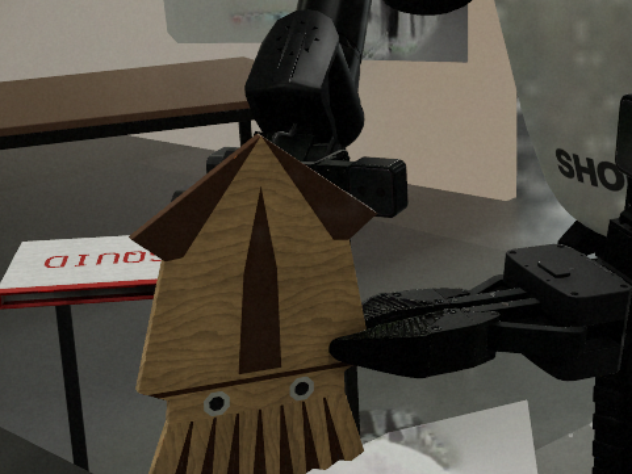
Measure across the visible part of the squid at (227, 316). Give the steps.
Real size ≈ 11.5 cm
Opposite edges: (150, 320), (362, 311)
Apparent size = √((362 − 150)² + (320 − 311)²) = 212 px
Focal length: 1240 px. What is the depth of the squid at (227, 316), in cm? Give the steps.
Depth = focal length × real size ÷ apparent size = 1240 × 11.5 ÷ 212 = 67.3 cm
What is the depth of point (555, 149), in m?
1.01
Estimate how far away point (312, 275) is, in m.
0.65
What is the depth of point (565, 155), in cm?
100.6
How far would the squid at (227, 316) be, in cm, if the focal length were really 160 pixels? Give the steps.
Depth = focal length × real size ÷ apparent size = 160 × 11.5 ÷ 212 = 8.7 cm
